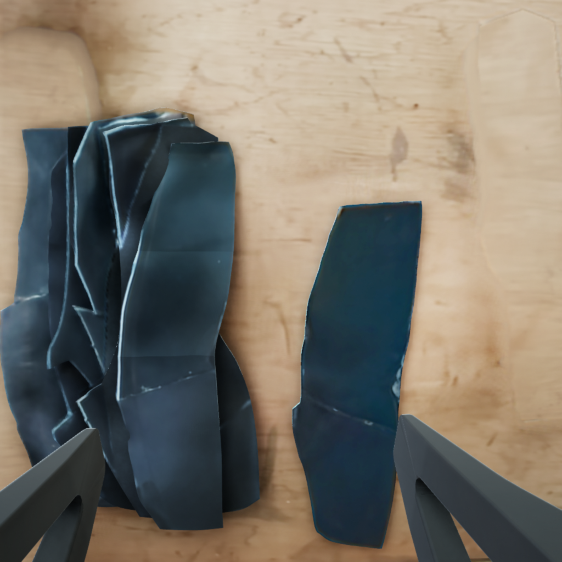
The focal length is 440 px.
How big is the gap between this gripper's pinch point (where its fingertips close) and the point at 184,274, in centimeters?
11.6

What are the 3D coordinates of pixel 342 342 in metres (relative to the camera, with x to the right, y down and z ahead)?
(0.033, 0.033, 0.235)

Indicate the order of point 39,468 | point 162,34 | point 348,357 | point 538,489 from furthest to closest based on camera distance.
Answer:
point 538,489 → point 348,357 → point 162,34 → point 39,468

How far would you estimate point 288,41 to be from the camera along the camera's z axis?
8.14 inches

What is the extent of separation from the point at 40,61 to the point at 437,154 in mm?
196

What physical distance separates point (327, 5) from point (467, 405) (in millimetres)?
219

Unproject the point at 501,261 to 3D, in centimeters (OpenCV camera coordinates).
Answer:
(11.5, -1.0, 23.0)

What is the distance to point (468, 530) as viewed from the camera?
0.076 m

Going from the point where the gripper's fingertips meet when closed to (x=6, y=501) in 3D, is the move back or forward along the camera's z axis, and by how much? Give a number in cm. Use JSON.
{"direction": "back", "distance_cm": 3.7}

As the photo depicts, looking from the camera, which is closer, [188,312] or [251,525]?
[188,312]

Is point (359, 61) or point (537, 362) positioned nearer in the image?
point (359, 61)

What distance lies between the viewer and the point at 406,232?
22.3 centimetres

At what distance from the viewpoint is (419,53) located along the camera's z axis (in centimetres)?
20.9

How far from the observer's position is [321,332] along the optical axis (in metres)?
0.233

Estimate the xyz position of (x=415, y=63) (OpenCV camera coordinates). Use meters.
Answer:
(0.064, -0.104, 0.209)

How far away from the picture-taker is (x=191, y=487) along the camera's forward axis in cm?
23.1

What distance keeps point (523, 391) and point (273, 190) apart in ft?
0.581

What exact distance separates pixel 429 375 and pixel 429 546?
15.8 cm

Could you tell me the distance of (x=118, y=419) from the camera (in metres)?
0.225

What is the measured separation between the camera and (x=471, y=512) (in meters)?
0.075

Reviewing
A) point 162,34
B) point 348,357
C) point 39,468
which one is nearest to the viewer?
point 39,468

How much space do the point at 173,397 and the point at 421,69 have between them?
20.1 centimetres

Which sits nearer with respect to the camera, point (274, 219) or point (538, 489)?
point (274, 219)

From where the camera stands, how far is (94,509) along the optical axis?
0.103m

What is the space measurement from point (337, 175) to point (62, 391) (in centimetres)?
17.8

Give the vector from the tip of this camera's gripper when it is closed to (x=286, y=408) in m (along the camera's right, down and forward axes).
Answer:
(0.011, 0.031, 0.134)

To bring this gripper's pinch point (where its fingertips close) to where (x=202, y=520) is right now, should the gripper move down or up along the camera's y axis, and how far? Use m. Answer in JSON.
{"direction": "down", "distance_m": 0.090}
